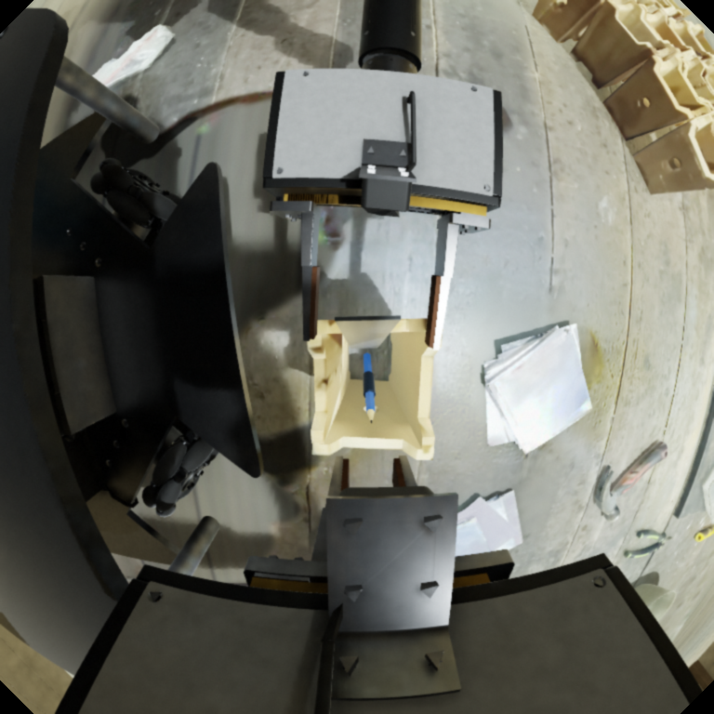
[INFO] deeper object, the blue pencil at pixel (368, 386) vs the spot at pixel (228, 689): the blue pencil at pixel (368, 386)
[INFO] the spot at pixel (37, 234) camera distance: 9.1 inches
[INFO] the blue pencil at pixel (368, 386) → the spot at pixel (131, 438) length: 9.6 inches
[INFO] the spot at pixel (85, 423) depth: 8.5 inches
